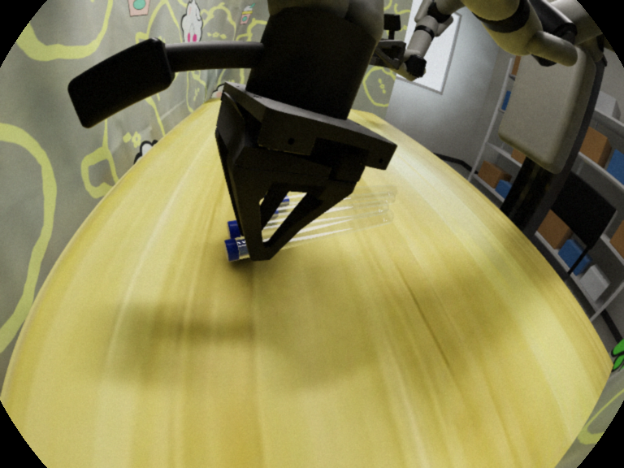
Measured from the camera, the clear test tube near (318, 228) is 192 millimeters away.
Of pixel (392, 288) and pixel (400, 55), the one with the larger depth is pixel (400, 55).
Pixel (519, 68) has a depth from the camera of 303 millimeters.
Seen from the camera, pixel (335, 54) lies at a depth of 82 millimeters.
From the viewpoint of this photo, pixel (308, 416) is 98 millimeters away.
The extra depth of pixel (467, 368) over pixel (153, 370) is 26 millimeters.
The segment joining pixel (308, 416) and the clear test tube near (318, 228) has a length of 134 millimeters.
